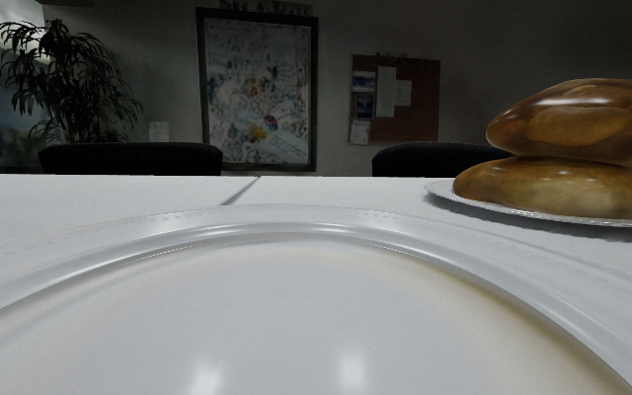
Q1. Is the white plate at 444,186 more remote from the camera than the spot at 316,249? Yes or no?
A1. yes

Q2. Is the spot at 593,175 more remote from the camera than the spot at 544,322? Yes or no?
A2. yes

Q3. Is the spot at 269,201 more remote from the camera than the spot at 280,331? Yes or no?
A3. yes

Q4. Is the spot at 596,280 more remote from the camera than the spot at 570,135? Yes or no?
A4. no

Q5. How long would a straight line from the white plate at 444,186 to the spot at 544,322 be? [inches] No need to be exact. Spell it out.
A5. nine inches

